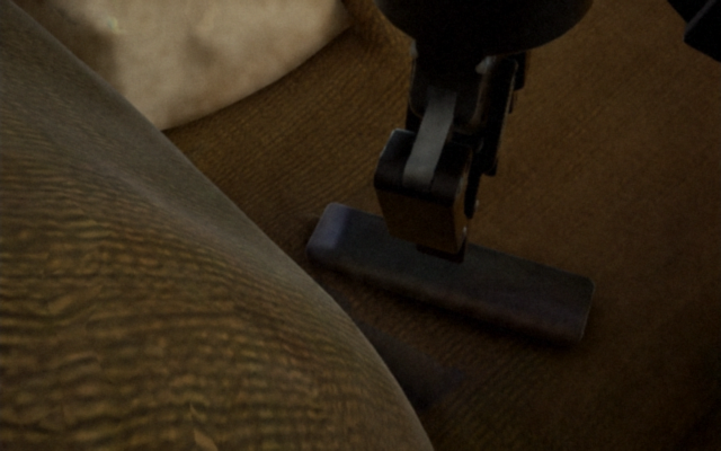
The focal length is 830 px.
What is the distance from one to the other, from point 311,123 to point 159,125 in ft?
0.311

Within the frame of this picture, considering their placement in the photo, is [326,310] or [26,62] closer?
[326,310]

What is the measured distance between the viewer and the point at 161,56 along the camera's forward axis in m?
0.498

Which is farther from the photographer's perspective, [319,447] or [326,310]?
[326,310]

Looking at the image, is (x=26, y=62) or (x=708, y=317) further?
(x=708, y=317)

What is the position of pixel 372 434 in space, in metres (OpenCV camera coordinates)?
(0.003, 0.055, 0.219)

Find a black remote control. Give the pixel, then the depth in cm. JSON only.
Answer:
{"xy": [470, 284], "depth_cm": 42.3}

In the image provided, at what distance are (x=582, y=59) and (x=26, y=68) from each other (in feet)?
1.224

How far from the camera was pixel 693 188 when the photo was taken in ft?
1.544

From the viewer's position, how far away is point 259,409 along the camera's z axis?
177mm

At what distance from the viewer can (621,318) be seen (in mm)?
425

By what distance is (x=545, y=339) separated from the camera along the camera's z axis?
1.369 feet

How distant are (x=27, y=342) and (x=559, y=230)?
378mm

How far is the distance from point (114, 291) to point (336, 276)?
28.2 centimetres

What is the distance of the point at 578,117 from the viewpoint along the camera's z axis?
0.521 m

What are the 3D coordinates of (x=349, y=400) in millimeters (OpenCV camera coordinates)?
(-3, 45, 214)

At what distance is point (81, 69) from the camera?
1.062 feet

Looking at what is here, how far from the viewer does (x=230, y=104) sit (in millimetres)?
537
